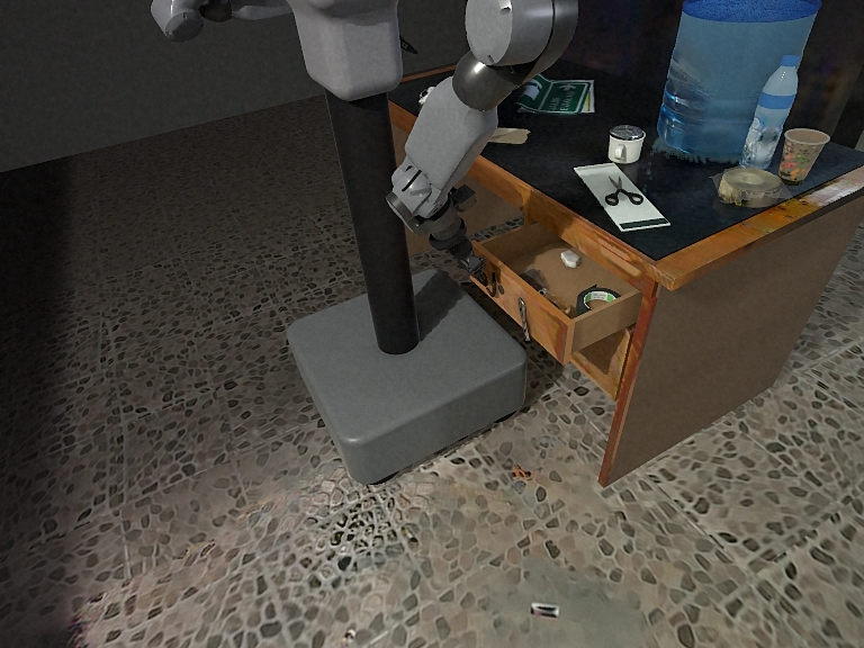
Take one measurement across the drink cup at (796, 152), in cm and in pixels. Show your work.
Physical span ≈ 6.8 cm
Edge pixels: (784, 145), (813, 164)
Apparent span = √((813 - 784)² + (164 - 145)²) = 35 px
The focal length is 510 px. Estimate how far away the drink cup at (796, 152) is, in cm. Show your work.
Depth = focal length · physical span / apparent span = 510 · 6.8 / 35 = 99.1 cm
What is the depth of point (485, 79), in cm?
63.9
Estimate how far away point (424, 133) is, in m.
0.757
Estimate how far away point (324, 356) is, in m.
1.533
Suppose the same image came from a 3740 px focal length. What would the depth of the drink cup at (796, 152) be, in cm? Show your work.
Depth = focal length · physical span / apparent span = 3740 · 6.8 / 35 = 726.6 cm
